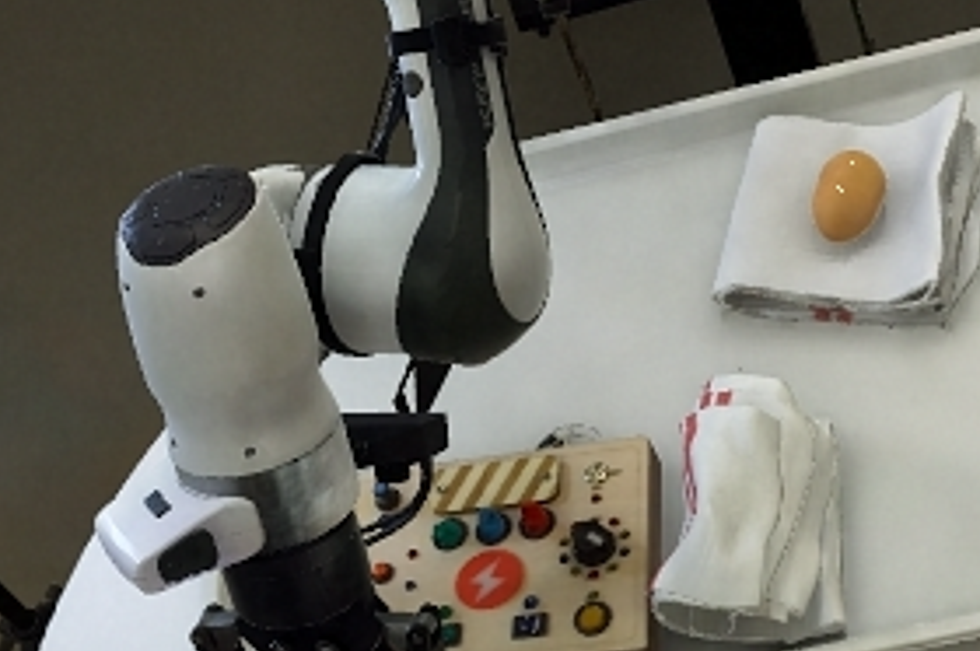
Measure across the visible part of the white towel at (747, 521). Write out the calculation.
True size ≈ 16.0 cm
Edges: (747, 374), (747, 639)
Apparent size = 639 - 374 = 265 px
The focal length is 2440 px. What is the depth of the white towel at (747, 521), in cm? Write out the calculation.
Distance = focal length * true size / apparent size = 2440 * 16.0 / 265 = 147.3 cm
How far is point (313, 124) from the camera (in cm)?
280.2
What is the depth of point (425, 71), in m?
1.189
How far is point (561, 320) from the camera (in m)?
1.609
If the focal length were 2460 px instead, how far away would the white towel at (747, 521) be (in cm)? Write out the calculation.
Distance = focal length * true size / apparent size = 2460 * 16.0 / 265 = 148.5 cm
